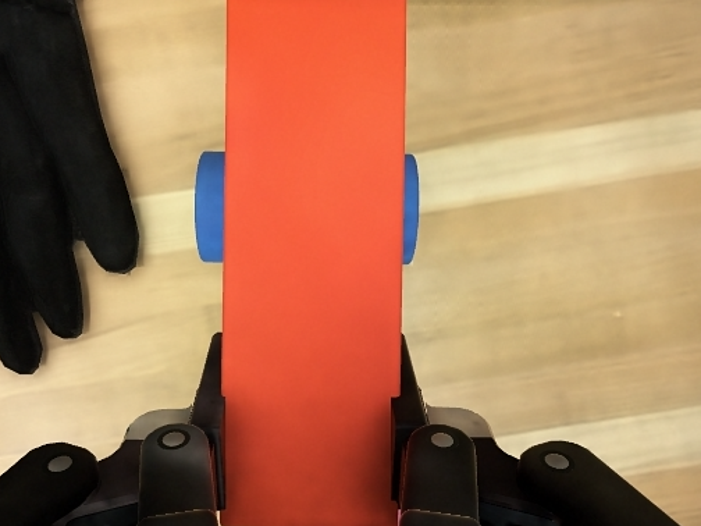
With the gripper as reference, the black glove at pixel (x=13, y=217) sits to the left.
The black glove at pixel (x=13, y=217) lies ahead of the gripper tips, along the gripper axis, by thirteen centimetres.
